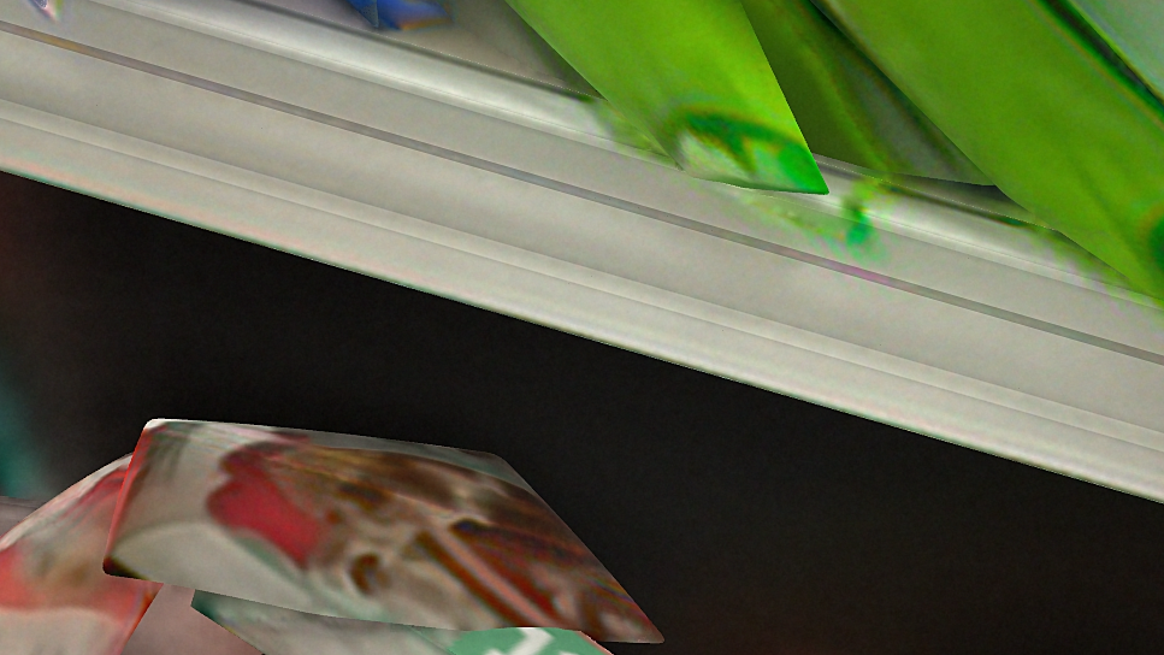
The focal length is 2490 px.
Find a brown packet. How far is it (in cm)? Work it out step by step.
Pixel: (277, 515)
Edges: (117, 500), (592, 553)
Size in the image = √((592 − 117)² + (553 − 500)²) = 478 px
True size ≈ 14.9 cm
Distance from the camera = focal length × true size ÷ size in the image = 2490 × 14.9 ÷ 478 = 77.6 cm
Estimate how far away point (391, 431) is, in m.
0.87
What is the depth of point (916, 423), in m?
0.66
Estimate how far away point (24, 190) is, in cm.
83.8
